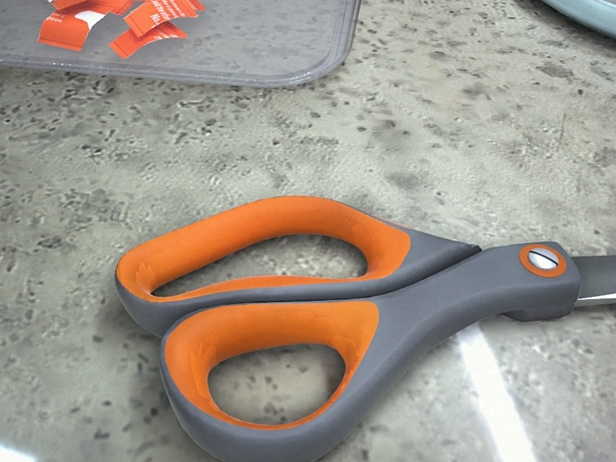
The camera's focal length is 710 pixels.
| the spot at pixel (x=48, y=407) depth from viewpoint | 0.165 m |
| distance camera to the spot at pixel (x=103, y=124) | 0.244 m |
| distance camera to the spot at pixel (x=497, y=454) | 0.157 m |
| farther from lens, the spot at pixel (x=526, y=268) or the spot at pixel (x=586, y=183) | The spot at pixel (x=586, y=183) |
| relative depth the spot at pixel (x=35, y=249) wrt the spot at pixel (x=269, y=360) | 0.026 m |
